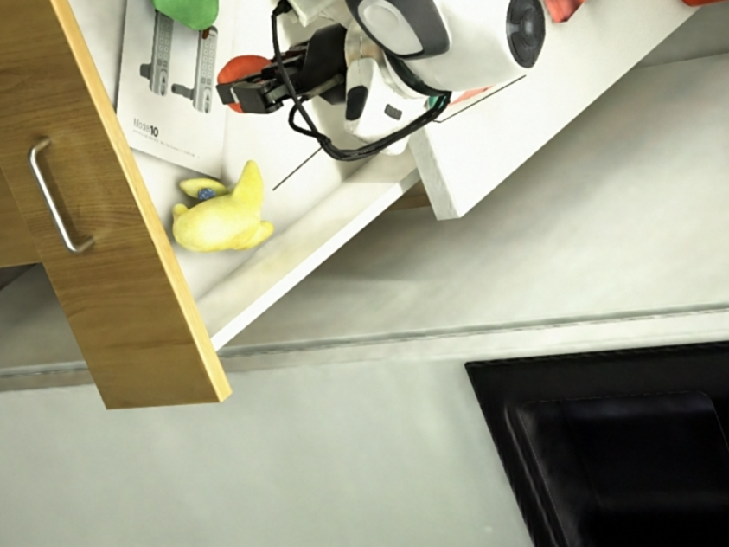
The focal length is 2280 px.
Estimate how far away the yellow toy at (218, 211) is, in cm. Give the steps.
Physical size ~ 7.2 cm
Opposite edges: (209, 179), (230, 248)
Size in pixels = sqrt((230 - 209)**2 + (248 - 179)**2) = 72 px
Distance = focal length * physical size / size in pixels = 2280 * 7.2 / 72 = 228.0 cm
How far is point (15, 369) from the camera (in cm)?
266.9
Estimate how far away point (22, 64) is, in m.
2.026
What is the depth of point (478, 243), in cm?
246.1
